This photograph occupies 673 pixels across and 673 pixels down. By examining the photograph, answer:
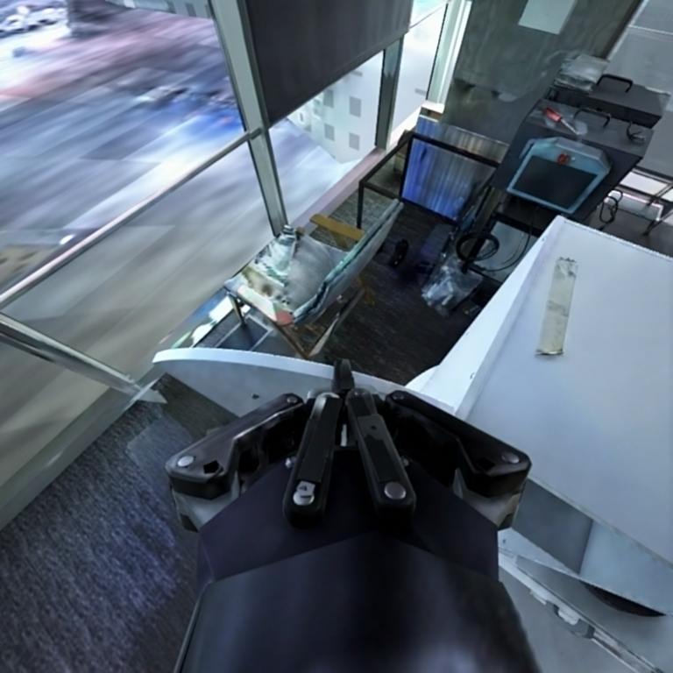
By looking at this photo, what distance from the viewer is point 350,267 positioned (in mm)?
1050

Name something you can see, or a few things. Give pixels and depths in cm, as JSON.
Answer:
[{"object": "lounge chair", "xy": [294, 264], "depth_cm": 175.8}]

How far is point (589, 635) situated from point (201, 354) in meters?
0.834

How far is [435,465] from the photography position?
118mm

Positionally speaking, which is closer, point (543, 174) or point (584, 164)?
point (584, 164)

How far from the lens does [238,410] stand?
0.385 m

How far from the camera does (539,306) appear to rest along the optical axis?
268 millimetres

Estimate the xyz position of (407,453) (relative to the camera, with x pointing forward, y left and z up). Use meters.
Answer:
(0.130, -0.032, -0.053)

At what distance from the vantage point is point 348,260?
1.058m

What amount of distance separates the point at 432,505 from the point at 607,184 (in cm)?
170.9

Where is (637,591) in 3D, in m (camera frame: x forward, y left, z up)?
(0.282, -0.297, -0.252)

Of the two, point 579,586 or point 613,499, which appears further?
point 579,586

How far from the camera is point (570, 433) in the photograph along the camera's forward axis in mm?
216

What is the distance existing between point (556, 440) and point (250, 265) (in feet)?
5.829

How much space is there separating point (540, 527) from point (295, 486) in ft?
1.466

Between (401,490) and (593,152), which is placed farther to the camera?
(593,152)

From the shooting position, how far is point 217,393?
30.4 centimetres

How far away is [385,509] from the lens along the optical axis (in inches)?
3.07
